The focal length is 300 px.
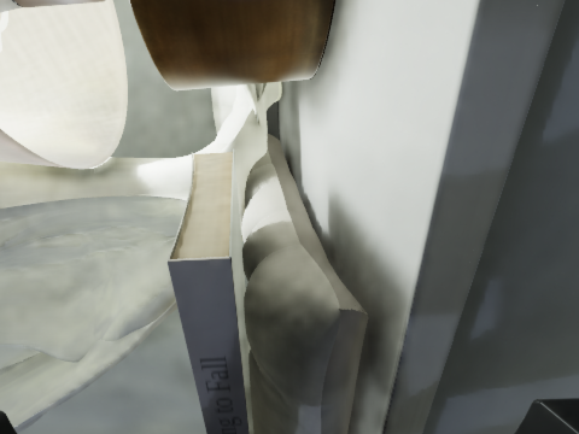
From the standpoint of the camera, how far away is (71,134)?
0.286m

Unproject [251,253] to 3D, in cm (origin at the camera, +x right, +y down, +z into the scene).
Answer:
(-2.9, 2.7, 21.3)

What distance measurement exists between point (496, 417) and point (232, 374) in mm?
158

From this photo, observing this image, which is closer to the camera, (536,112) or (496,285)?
(536,112)

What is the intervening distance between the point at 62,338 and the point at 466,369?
0.504m

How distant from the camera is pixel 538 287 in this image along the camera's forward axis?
0.135m

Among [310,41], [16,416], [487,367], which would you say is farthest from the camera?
[16,416]

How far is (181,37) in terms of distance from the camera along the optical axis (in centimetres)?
17.2

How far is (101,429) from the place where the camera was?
0.798 meters

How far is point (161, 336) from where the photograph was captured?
682 mm

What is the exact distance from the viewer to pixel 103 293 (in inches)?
15.89

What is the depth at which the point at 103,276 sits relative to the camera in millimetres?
399

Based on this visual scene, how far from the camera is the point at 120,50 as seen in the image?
0.326 m

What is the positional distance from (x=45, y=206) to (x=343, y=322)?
33.3 centimetres

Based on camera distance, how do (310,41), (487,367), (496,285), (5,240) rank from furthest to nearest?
1. (5,240)
2. (310,41)
3. (487,367)
4. (496,285)

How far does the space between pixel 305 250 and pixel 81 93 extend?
0.307 m

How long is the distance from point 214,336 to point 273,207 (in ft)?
0.550

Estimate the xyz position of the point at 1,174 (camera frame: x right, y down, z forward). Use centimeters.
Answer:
(-27.6, -4.0, 26.4)

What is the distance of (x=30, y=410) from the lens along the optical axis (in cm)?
38.6

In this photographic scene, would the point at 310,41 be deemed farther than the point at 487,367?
Yes

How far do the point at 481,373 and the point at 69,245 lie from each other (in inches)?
16.86

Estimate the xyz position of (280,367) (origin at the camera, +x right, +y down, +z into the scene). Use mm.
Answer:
(-6, 74, 144)

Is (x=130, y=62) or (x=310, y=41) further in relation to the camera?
(x=130, y=62)
